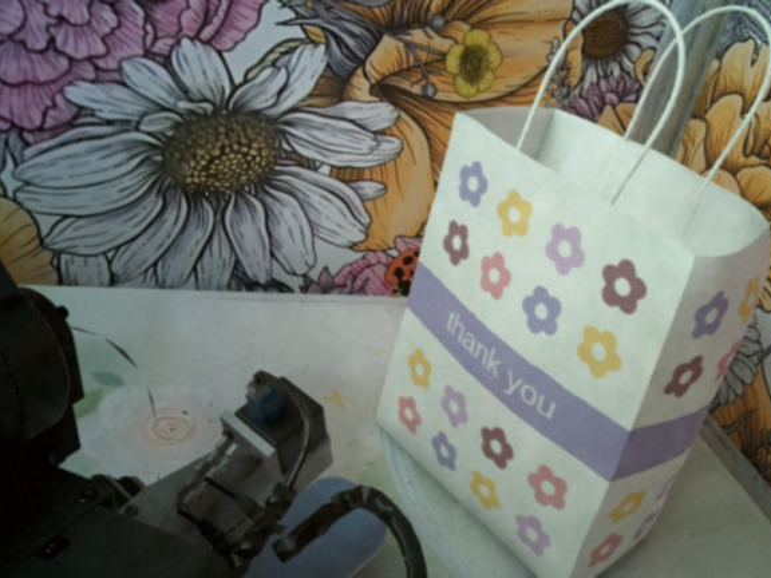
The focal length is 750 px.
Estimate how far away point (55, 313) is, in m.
0.237
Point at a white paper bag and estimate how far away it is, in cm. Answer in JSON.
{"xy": [520, 356], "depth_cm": 47.1}
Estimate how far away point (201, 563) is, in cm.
20.4
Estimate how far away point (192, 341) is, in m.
0.645
